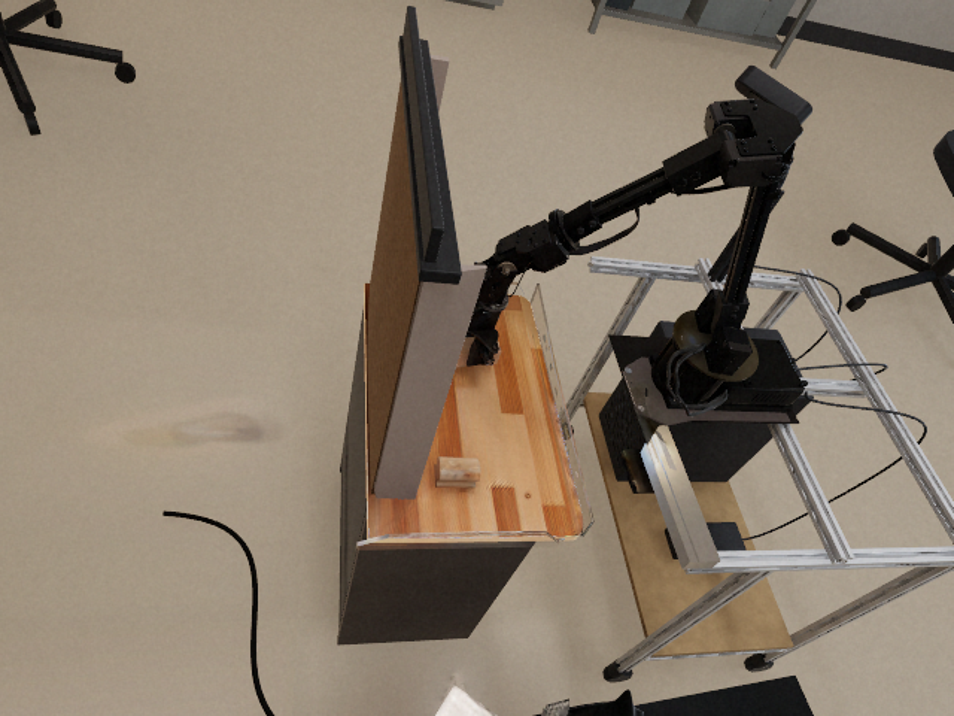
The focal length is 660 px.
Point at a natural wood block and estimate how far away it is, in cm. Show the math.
Position in the image: (461, 476)
Opposite edges: (433, 471), (479, 473)
Apparent size = √((479 − 433)² + (473 − 471)²) = 46 px
True size ≈ 5.4 cm
Depth = focal length × true size / apparent size = 660 × 5.4 / 46 = 77.5 cm
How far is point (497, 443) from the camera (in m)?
0.839
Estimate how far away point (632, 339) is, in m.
0.957
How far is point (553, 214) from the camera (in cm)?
70.5
